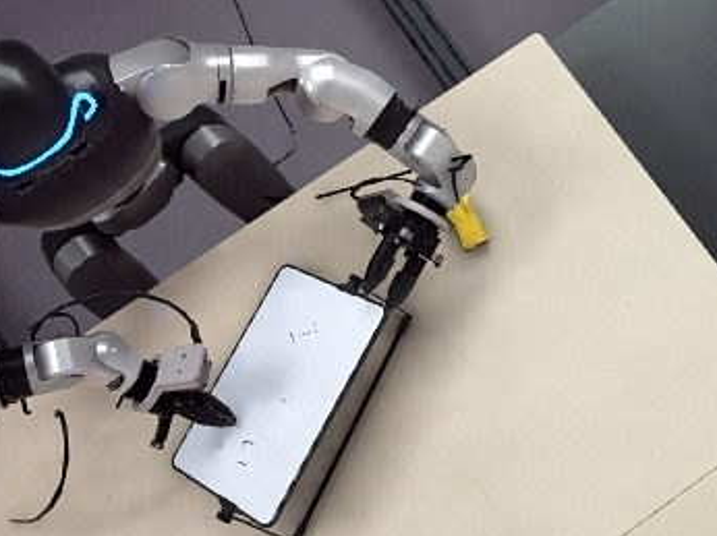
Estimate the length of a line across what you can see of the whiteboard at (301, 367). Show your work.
Physical size ≈ 31.4 cm
Endpoints: (224, 523), (344, 283)
Size in the image = √((344 - 224)² + (523 - 283)²) = 268 px
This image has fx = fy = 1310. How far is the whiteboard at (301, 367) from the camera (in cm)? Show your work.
Distance = focal length · physical size / size in the image = 1310 · 31.4 / 268 = 153.5 cm
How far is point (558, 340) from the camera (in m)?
1.639
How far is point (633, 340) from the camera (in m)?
1.636
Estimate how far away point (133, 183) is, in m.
1.589
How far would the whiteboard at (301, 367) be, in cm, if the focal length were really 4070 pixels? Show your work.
Distance = focal length · physical size / size in the image = 4070 · 31.4 / 268 = 476.9 cm
